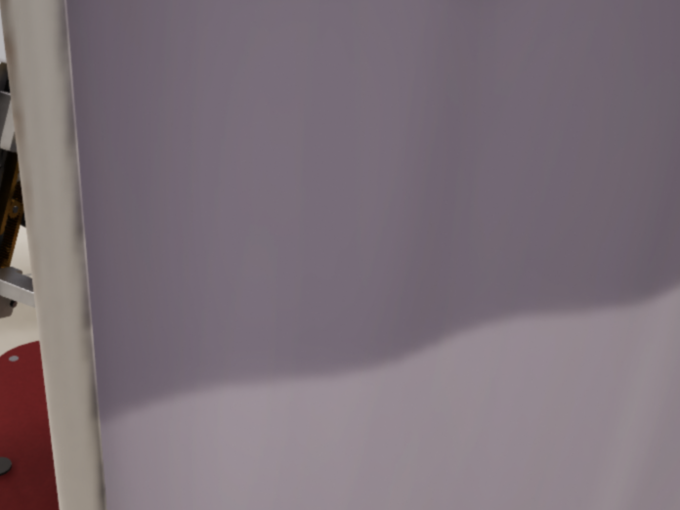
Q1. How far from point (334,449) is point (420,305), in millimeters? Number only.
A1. 90

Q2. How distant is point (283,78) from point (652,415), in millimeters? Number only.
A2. 395

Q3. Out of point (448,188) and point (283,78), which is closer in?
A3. point (283,78)

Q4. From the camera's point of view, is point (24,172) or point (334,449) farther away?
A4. point (334,449)

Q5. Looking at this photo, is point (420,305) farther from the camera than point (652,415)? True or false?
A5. false

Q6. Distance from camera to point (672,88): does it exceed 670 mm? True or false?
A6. false

